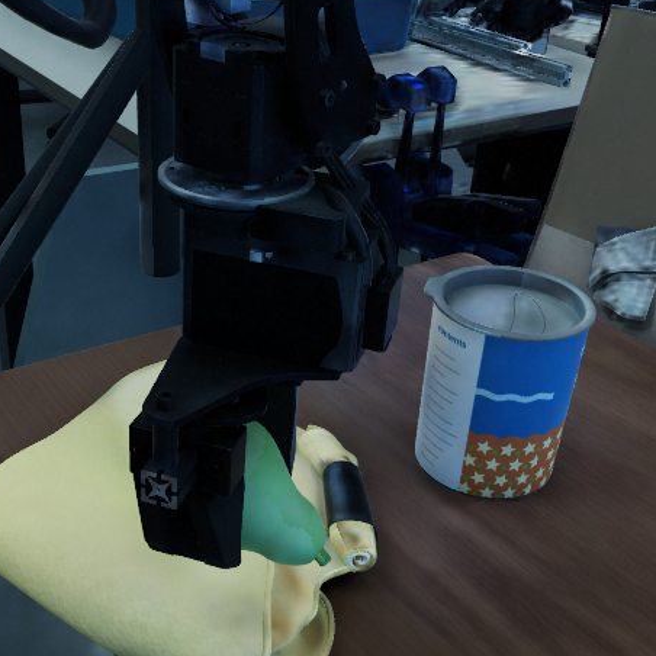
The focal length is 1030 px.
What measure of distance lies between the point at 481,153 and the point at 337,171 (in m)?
0.92

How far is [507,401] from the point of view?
0.41m

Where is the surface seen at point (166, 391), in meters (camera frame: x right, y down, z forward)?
(-0.039, 0.015, 0.249)

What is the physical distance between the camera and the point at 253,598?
33.2cm

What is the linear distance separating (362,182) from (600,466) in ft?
0.79

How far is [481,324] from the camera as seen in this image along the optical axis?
41.8 centimetres

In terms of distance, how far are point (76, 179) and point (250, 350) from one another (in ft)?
0.83

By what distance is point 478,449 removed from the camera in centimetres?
42.2

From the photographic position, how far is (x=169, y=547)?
0.29 m

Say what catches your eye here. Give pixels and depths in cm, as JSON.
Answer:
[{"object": "can", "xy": [529, 349], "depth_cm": 39.8}]

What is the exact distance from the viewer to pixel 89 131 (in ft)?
1.60

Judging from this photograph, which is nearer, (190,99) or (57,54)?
(190,99)

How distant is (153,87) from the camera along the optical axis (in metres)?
0.50

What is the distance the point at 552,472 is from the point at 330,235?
0.24 m

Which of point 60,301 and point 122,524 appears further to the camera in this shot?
point 60,301

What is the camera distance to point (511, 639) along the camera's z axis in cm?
36.3

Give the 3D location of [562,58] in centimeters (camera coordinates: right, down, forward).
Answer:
(23.4, -26.9, 104.5)

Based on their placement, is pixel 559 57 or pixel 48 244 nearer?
pixel 48 244
